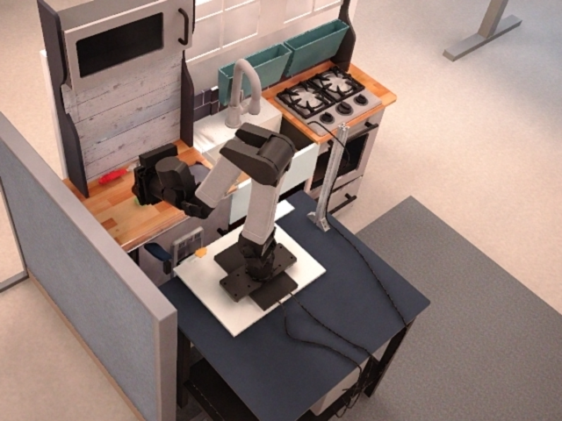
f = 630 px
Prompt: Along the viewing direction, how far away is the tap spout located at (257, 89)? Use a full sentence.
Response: The camera is separated from the tap spout located at (257, 89) by 1.67 m.

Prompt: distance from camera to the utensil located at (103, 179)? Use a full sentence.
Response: The utensil located at (103, 179) has a depth from the camera of 1.66 m.

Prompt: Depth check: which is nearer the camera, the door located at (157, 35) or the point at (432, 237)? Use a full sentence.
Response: Comparing how far the door located at (157, 35) and the point at (432, 237) are from the camera, the nearer is the door located at (157, 35).

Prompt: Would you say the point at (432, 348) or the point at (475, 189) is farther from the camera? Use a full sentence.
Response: In terms of distance to the camera, between the point at (432, 348) and the point at (475, 189) the larger belongs to the point at (475, 189).

